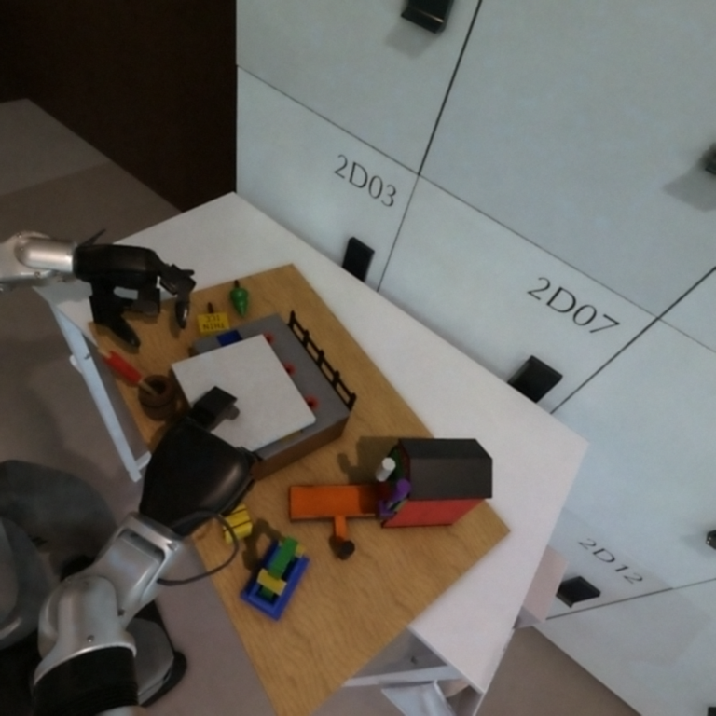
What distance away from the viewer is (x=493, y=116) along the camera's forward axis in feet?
1.79

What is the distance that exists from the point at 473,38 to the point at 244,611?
0.69 metres

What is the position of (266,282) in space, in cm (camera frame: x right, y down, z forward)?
(-15.5, -12.7, 73.8)

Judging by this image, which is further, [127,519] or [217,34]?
[217,34]

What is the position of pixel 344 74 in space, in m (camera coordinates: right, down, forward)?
(-0.020, -0.410, 0.632)

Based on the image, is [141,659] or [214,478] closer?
[214,478]

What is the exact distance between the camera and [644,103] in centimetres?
45.4

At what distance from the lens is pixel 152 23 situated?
4.675 feet

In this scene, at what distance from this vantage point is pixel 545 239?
0.59 meters

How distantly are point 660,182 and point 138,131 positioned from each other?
6.421 feet

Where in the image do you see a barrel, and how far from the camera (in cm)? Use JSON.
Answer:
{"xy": [168, 405], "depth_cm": 52.8}

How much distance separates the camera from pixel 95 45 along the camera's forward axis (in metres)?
1.66

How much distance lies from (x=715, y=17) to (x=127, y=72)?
1.88 m

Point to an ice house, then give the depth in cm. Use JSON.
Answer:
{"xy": [450, 461], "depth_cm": 46.0}

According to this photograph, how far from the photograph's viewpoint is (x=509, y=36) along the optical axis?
49.1 cm

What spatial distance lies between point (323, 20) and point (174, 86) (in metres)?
1.20

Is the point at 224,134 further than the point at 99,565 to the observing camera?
Yes

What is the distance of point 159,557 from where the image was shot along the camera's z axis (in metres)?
0.36

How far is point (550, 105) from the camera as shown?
0.50 metres
